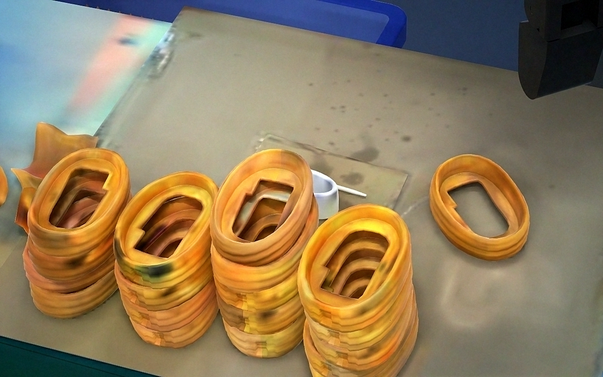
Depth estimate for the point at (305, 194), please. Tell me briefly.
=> 84.7cm from the camera.
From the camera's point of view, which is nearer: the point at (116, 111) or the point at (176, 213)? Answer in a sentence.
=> The nearer one is the point at (176, 213).
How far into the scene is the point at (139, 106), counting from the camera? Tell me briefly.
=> Somewhere near 107.1cm.
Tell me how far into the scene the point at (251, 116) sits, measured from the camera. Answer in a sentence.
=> The camera is 105.6cm from the point at (251, 116).
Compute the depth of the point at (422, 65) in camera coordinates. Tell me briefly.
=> 109.2cm, roughly.
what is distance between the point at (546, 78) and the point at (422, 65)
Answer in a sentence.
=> I'd say 31.1cm.
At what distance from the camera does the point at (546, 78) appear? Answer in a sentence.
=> The depth is 78.6cm.
